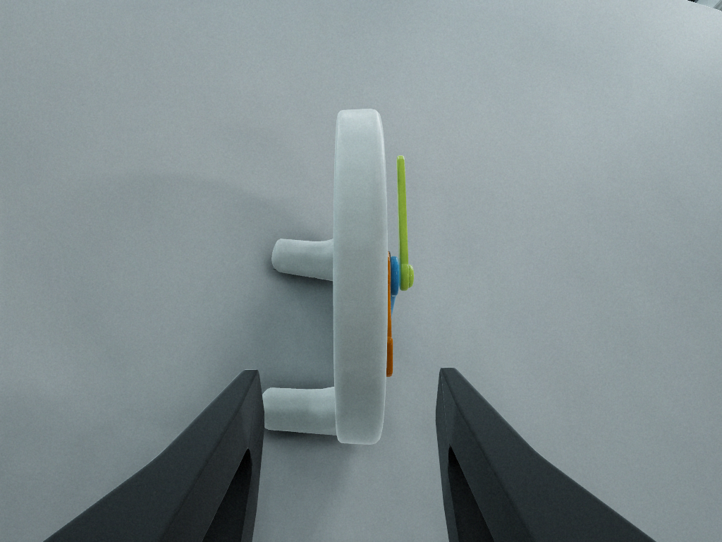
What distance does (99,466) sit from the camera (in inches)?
6.01

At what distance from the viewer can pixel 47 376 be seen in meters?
0.160

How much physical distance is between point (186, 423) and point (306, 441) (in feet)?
0.121

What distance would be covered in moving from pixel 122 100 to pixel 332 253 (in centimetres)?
10.6

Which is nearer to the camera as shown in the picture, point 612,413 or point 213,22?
point 612,413

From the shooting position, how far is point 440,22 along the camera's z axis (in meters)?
0.323

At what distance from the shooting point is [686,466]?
21.9 centimetres

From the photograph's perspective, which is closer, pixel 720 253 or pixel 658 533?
pixel 658 533

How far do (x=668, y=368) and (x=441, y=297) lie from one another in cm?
10.9

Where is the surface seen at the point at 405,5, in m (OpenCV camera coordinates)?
(0.026, -0.153, 0.320)

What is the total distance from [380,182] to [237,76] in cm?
15.5

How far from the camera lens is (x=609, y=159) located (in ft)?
1.015

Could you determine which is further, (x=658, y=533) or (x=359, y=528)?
(x=658, y=533)

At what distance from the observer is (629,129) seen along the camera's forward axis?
0.332 meters

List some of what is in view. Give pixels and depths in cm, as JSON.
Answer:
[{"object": "white teaching clock", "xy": [356, 186], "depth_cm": 11.9}]

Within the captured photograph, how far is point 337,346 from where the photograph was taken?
11.8 cm

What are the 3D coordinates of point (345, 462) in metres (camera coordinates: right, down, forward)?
(-0.005, 0.060, 0.176)

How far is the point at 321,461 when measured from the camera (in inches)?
6.82
